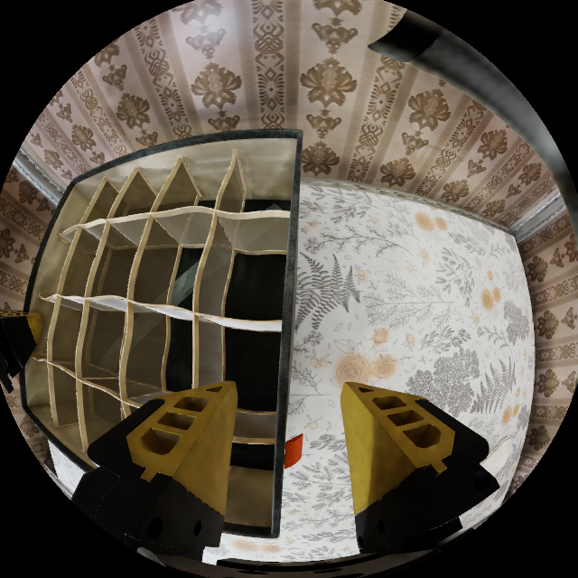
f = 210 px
Which one is farther, camera-wise: point (328, 430) or point (225, 433)? Use a full sentence.
From the camera's viewpoint, the farther of point (328, 430) and point (225, 433) is point (328, 430).
What's the camera's distance to point (125, 435), in centimeters? Roughly is fine. Use a full sentence.
Looking through the camera, point (125, 435) is about 3 centimeters away.
Of point (358, 404) and point (202, 156), which lies nearer to the camera? Use a full sentence.
Of point (358, 404) and point (202, 156), the one in front from the camera's view is point (358, 404).
Point (197, 86) — depth, in centimeters? Roughly is fine. Use a full sentence.
From the viewpoint of this photo, point (197, 86) is 16 centimeters away.
What is the distance between point (411, 344) and point (125, 435), measured point to point, in centimeters? Roughly is fine. Use a full sentence.
The estimated distance from point (125, 435) to point (411, 344) is 28 centimeters.
